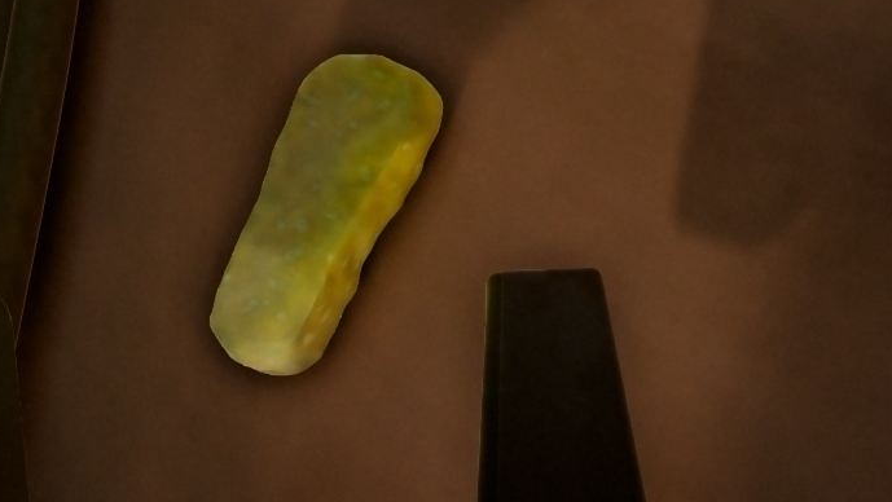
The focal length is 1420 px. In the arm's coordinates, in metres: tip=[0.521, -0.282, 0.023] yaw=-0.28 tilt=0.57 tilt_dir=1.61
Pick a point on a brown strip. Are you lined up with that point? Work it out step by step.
Brown strip: pixel (3, 174)
Where the gripper would land: (381, 499)
Offset right in the image ≈ -0.033 m
Offset up in the image ≈ 0.028 m
Image right, in the arm's axes = (cos(yaw), sin(yaw)) = (cos(-0.28), sin(-0.28)) = (0.961, -0.276)
Image up, in the arm's axes = (-sin(yaw), cos(yaw)) = (0.276, 0.961)
Move = offset right * image right + offset up * image up = -0.033 * (0.961, -0.276) + 0.028 * (0.276, 0.961) = (-0.024, 0.036) m
New position = tip + move = (0.521, -0.282) + (-0.024, 0.036) = (0.497, -0.246) m
Distance to move = sqrt((-0.024)^2 + 0.036^2) = 0.043 m
Lined up (within 0.02 m)? 0.043 >= 0.02, so no
